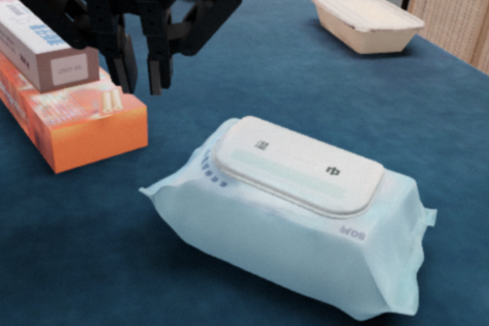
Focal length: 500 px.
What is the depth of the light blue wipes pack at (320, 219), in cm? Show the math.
Actual span: about 17.5 cm
Endpoints: (187, 161), (420, 264)
Span in the image = sqrt((420 - 187)^2 + (264 - 161)^2) = 255 px
Distance from the camera = focal length * actual span / span in the image = 500 * 17.5 / 255 = 34.3 cm
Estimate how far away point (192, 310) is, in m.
0.32
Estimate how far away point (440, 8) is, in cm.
168.1
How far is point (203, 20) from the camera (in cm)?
28.4
